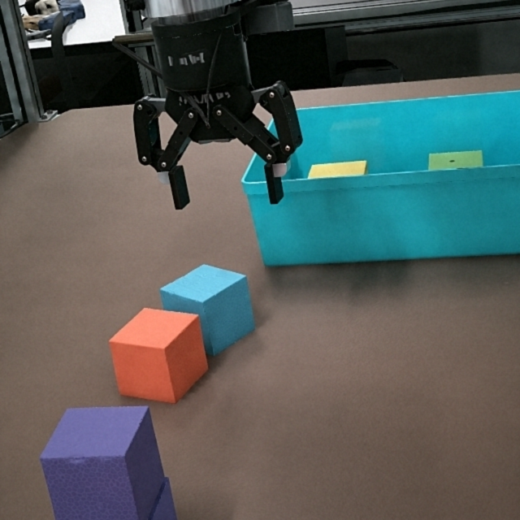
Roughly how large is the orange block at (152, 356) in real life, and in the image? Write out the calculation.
Actual span ≈ 8.3 cm
Edge pixels: (113, 364), (203, 348)
Span in the image = √((203 - 113)² + (364 - 348)²) = 91 px
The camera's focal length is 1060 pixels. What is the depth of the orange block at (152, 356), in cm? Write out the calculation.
Depth = focal length × actual span / span in the image = 1060 × 8.3 / 91 = 96.7 cm
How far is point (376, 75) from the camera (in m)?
2.74
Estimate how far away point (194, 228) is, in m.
1.29
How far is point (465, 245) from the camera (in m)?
1.11
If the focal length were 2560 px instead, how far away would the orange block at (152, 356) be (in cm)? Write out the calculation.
Depth = focal length × actual span / span in the image = 2560 × 8.3 / 91 = 233.5 cm
